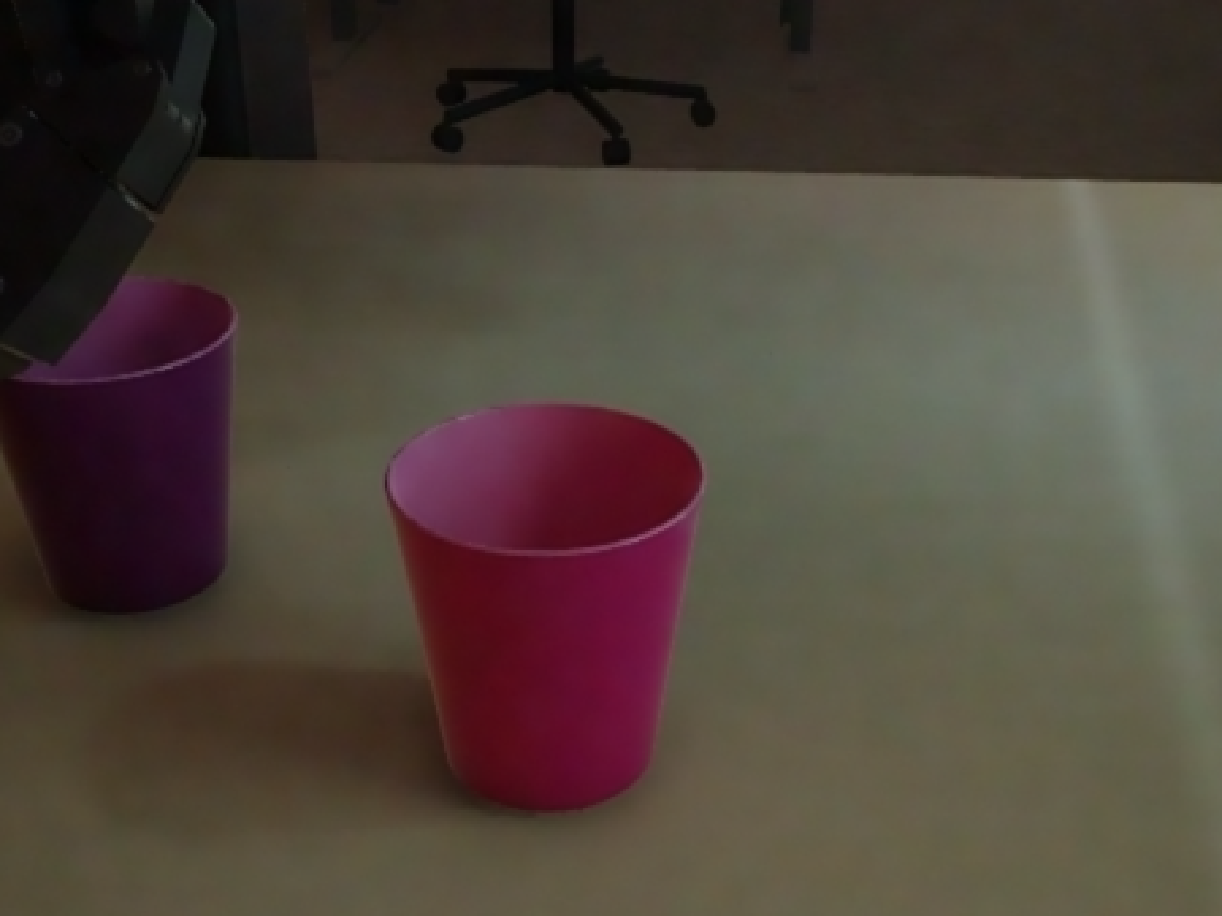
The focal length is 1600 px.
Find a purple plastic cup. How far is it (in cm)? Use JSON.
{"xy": [136, 543], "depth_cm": 46.3}
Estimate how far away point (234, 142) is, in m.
0.92
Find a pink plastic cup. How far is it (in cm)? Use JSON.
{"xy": [554, 602], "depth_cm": 35.8}
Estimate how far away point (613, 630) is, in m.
0.37
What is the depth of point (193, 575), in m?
0.48
